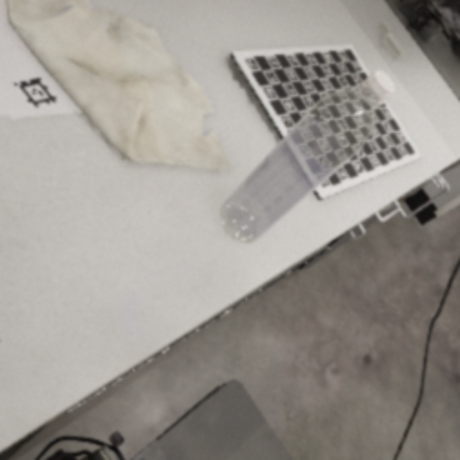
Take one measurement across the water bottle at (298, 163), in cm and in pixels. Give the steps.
Real size ≈ 7.1 cm
Endpoints: (278, 142), (320, 185)
Size in the image = √((320 − 278)² + (185 − 142)²) = 60 px
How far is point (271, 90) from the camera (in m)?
0.917
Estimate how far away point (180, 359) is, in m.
1.598
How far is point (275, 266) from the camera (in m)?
0.755
